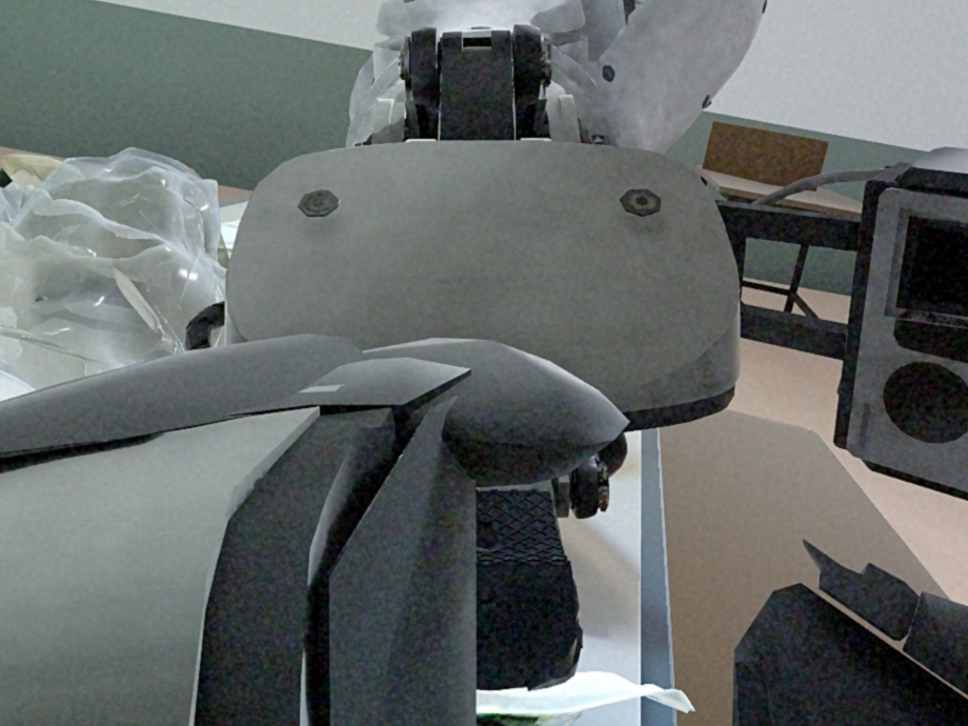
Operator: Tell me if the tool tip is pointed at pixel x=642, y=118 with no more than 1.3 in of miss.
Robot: No
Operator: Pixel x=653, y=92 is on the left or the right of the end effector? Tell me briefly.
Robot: To reach pixel x=653, y=92, the hand has to go right.
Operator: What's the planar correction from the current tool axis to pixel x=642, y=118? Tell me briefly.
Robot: Go 2.3 in right and 1.7 in up.
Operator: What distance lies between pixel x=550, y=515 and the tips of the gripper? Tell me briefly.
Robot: Pixel x=550, y=515 lies roughly 2.6 in from the fingertips.
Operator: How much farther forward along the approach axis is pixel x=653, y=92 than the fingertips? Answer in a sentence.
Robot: For the fingertips to be even with pixel x=653, y=92, the arm must advance 10.1 in.
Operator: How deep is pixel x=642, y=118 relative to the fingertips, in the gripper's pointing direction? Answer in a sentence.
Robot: For the fingertips to be even with pixel x=642, y=118, the arm must advance 9.8 in.
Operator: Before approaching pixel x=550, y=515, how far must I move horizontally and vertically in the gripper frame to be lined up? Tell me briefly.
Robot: The gripper should go 0.2 in right and 0.6 in down.
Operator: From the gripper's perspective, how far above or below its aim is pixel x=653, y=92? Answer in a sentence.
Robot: In the gripper's frame, pixel x=653, y=92 sits relative to its pointing line, up or down, at 2.1 in up.
